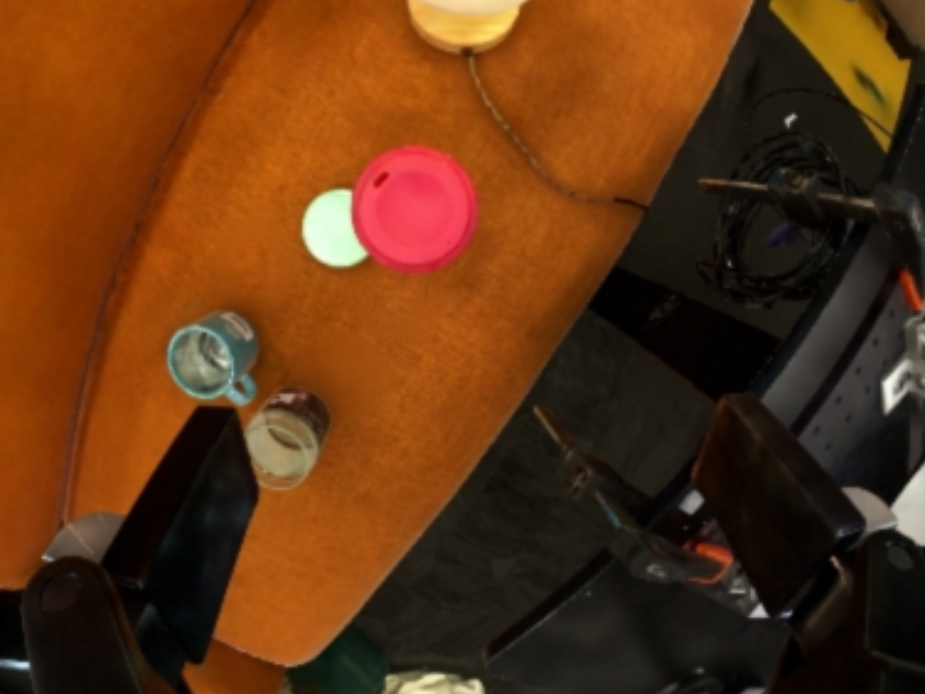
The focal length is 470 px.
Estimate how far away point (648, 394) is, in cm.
106.2
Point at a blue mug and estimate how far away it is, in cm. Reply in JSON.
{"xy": [222, 360], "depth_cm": 54.0}
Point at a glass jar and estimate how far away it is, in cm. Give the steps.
Position in the image: (286, 429)
Edges: (251, 420), (319, 454)
Span in the image = √((319 - 251)² + (454 - 420)²) = 76 px
True span ≈ 8.1 cm
Depth = focal length × true span / span in the image = 470 × 8.1 / 76 = 50.1 cm
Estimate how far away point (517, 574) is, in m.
1.220
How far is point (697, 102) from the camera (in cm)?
49.0
